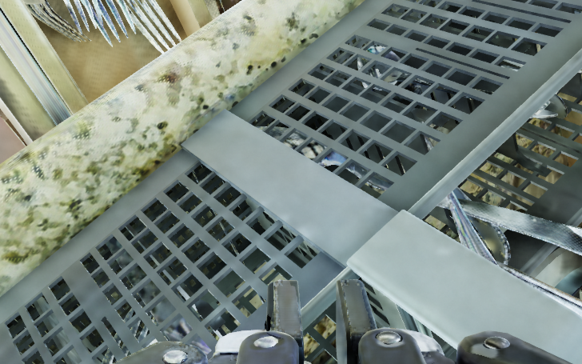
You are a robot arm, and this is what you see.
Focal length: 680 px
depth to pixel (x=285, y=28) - 369 millimeters.
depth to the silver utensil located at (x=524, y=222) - 335 millimeters.
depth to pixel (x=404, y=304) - 229 millimeters.
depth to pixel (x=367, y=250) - 249 millimeters.
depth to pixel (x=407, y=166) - 355 millimeters.
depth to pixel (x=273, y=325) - 155 millimeters.
